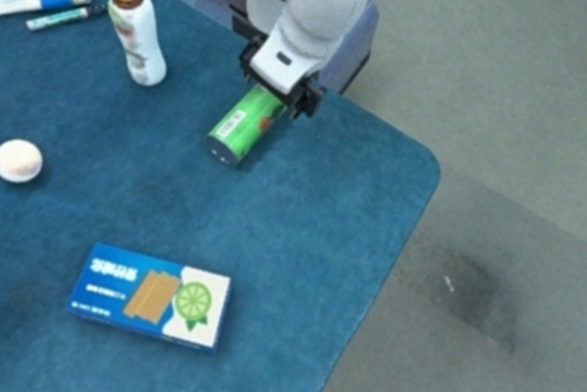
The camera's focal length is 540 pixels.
Before I pick it up, is the blue cookie box wider than 9 inches?
nope
Tell which is farther away: the white bottle at x=137, y=25 or the teal marker at x=79, y=15. Use a full sentence.
Of the white bottle at x=137, y=25 and the teal marker at x=79, y=15, the more remote from the camera is the teal marker.
Estimate the physical length of the blue cookie box from the picture. No need to be exact. Use a full sentence.
The object referred to as the blue cookie box is roughly 8 inches long.
How far away does the green can sit from the point where this was shot? No need to be exact. Use a full sentence.
The camera sees the green can at a depth of 33 inches.
